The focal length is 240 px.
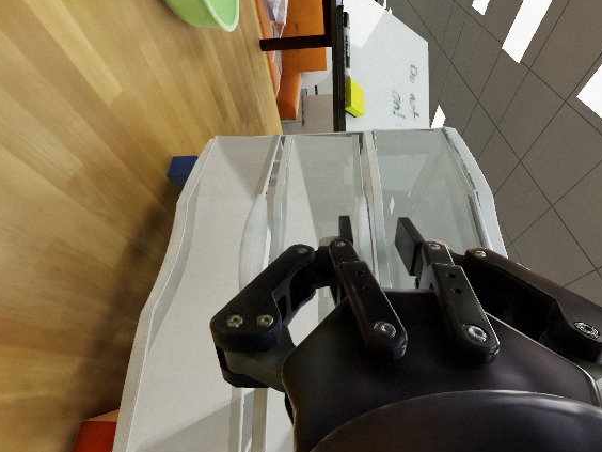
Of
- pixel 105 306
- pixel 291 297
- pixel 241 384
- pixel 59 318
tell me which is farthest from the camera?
pixel 105 306

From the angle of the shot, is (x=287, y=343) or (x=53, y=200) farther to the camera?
(x=53, y=200)

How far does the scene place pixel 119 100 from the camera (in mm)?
225

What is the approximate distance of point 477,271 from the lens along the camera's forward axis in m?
0.11

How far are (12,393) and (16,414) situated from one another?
13mm

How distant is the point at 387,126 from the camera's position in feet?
1.70

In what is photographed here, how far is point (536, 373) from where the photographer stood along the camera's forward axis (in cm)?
6.1

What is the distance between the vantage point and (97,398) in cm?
20.7

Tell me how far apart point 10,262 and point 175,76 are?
24.7 cm

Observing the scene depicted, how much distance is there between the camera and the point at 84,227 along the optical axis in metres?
0.20

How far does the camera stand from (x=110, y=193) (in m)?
0.22

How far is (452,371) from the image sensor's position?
0.06 m

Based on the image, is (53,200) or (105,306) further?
(105,306)

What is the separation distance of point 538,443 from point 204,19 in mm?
401

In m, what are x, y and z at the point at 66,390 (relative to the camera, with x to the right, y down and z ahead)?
(-0.157, 0.113, 0.185)

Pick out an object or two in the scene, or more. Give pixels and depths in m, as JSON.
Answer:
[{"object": "yellow eraser", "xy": [351, 108], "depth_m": 0.427}]

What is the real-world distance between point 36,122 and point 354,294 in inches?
8.68

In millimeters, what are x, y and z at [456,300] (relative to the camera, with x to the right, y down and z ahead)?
(53, 25, 77)
